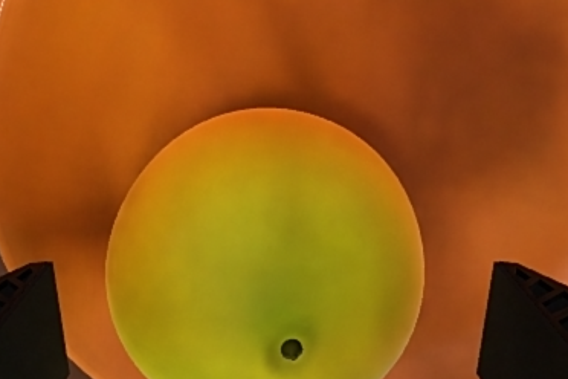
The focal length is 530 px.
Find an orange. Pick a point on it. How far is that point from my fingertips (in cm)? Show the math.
Where the fingertips would meet: at (272, 282), depth ≈ 12.4 cm
Orange: at (280, 312), depth ≈ 9.9 cm
Ahead = object depth - fingertip depth = 9.9 - 12.4 = -2.5 cm
Right of the fingertips ≈ 0.1 cm
Down from the fingertips ≈ 0.1 cm
Total distance = √(ahead² + right² + down²) = √((-2.5)² + 0.1² + 0.1²) = 2.5 cm
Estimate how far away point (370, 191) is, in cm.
10.5
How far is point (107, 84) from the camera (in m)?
0.13
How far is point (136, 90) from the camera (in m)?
0.14
